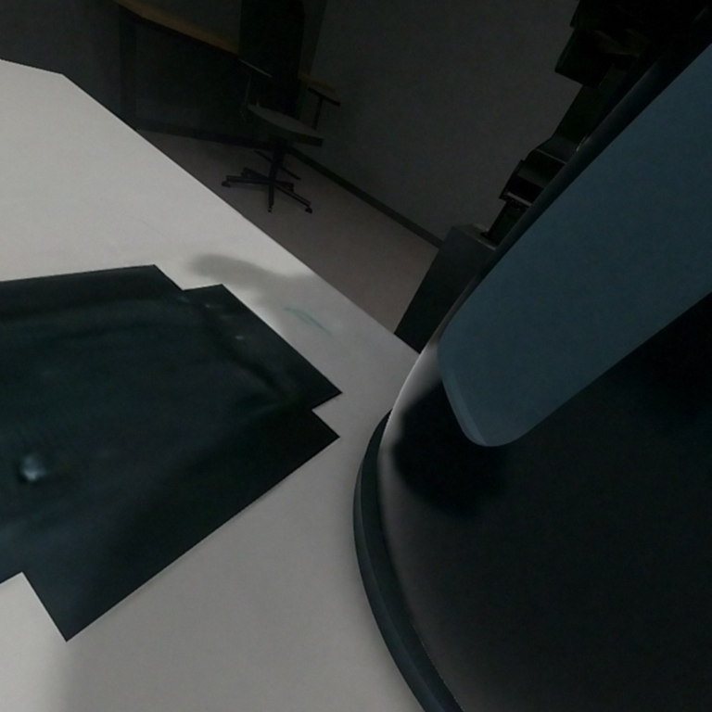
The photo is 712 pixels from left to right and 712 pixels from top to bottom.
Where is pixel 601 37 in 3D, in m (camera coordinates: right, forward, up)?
(0.150, 0.218, 0.195)

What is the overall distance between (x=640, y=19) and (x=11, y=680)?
0.941 feet

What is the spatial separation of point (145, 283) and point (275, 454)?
12.4cm

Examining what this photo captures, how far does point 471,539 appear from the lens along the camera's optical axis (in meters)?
0.076

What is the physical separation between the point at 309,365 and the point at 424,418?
104 mm

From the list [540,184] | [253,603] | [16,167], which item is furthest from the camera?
[540,184]

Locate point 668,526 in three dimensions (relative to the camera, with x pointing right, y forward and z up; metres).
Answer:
(0.044, 0.050, -0.024)

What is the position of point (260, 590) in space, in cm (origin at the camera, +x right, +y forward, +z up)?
(-2.9, 10.7, -7.0)

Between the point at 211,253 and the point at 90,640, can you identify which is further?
the point at 211,253

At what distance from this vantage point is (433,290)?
0.649 m

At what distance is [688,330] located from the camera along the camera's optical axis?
0.049 meters

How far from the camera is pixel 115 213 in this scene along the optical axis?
0.769ft

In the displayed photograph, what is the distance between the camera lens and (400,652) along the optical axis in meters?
0.099

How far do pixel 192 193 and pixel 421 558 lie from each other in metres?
0.326

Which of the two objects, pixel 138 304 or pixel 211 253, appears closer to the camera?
pixel 138 304

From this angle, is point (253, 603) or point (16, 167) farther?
point (16, 167)

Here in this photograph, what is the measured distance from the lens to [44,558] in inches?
3.70

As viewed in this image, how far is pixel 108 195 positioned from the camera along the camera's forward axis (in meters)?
0.249

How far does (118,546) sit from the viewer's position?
10.2cm

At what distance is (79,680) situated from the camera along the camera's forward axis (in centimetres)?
8.1

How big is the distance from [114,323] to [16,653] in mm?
122

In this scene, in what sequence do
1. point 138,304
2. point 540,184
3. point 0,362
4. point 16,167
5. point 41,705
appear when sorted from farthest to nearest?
1. point 540,184
2. point 16,167
3. point 138,304
4. point 0,362
5. point 41,705

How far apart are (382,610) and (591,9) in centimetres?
33.7
